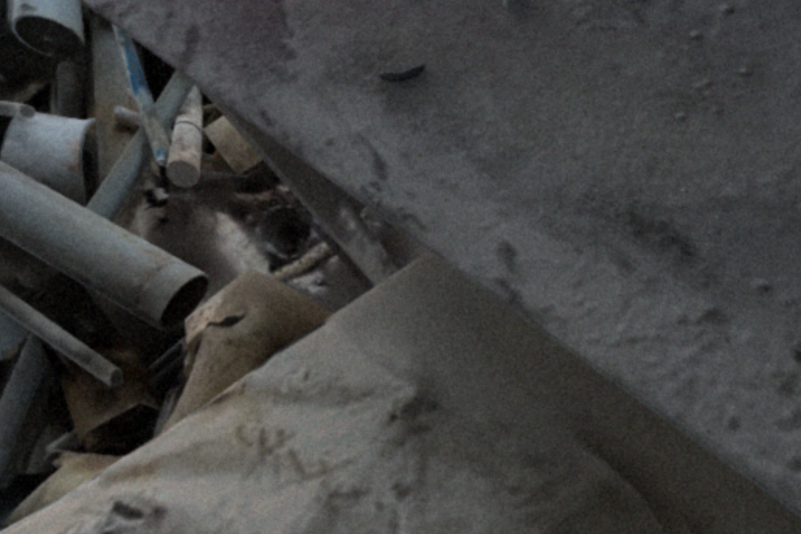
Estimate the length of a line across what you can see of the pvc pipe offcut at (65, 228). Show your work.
Real span: about 9.7 cm
Edge pixels: (47, 263), (79, 205)
Span in pixels = sqrt((79 - 47)^2 + (263 - 205)^2) = 66 px
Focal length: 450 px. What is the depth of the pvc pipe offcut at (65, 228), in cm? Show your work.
Depth = focal length * real span / span in pixels = 450 * 9.7 / 66 = 66.1 cm
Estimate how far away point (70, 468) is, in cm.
55.1
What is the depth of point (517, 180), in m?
0.165
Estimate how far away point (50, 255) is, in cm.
64.6
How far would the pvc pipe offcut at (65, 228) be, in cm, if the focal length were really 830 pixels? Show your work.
Depth = focal length * real span / span in pixels = 830 * 9.7 / 66 = 122.0 cm
